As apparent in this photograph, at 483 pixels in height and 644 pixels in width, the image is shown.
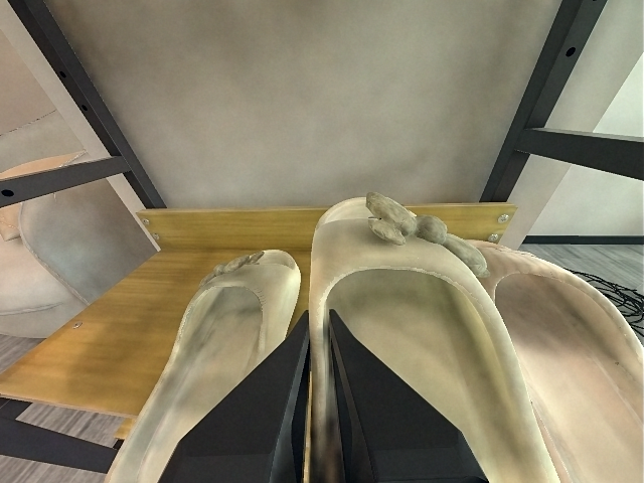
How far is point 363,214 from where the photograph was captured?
0.174 meters

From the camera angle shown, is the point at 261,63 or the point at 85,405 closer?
the point at 85,405

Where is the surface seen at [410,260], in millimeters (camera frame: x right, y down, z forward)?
(34, 7, 75)

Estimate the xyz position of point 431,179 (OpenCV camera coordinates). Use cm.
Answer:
(16.8, -9.5, 29.8)

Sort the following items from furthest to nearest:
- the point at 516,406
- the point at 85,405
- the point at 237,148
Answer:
the point at 237,148 > the point at 85,405 > the point at 516,406

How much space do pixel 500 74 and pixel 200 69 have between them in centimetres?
36.7

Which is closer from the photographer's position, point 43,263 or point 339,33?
point 339,33

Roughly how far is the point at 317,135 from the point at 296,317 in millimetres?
251

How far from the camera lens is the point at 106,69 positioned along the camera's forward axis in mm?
266

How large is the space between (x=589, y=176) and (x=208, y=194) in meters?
1.454

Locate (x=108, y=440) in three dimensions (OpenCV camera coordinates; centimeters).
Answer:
(-56.9, 52.9, 51.6)

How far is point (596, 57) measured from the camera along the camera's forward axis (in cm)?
20.8

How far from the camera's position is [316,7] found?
0.690 ft

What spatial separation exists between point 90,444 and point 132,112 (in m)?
0.466

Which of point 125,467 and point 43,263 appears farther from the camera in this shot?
point 43,263

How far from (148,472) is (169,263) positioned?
29.2 centimetres

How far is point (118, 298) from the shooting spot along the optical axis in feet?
0.912

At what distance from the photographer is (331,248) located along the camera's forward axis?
9.1cm

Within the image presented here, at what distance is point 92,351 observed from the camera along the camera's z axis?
21.4 cm

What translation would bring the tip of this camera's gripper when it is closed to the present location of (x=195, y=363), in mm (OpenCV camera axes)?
(-110, 63, 59)

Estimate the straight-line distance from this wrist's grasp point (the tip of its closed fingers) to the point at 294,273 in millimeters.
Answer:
140

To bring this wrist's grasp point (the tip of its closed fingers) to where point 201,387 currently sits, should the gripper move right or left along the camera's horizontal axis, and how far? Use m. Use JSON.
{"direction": "left", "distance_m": 0.095}

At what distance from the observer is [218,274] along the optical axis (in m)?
0.195

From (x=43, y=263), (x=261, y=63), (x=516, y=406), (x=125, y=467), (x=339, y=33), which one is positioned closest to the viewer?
(x=516, y=406)

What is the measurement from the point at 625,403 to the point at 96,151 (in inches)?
27.05

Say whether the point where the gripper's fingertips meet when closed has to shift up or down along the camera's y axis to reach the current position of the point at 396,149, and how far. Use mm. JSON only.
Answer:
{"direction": "up", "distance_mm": 177}

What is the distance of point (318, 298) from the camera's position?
3.26 inches
